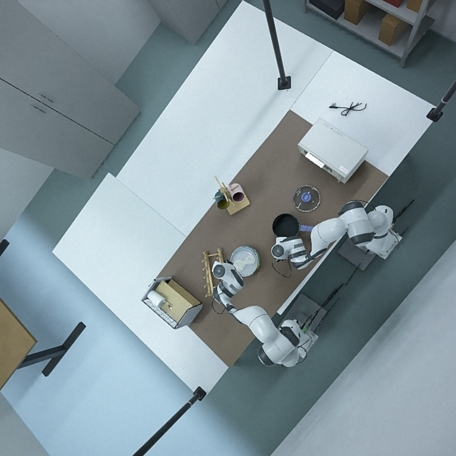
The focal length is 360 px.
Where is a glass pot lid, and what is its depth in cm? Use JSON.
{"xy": [307, 198], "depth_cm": 227.8}
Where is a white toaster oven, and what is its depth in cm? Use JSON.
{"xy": [316, 144], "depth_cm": 214.1}
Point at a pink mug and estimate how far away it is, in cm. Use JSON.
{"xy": [238, 195], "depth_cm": 231.7}
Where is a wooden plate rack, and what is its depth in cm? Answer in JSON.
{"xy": [208, 275], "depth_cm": 236.7}
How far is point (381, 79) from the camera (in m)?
2.275
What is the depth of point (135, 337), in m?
3.345
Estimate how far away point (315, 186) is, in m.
2.310
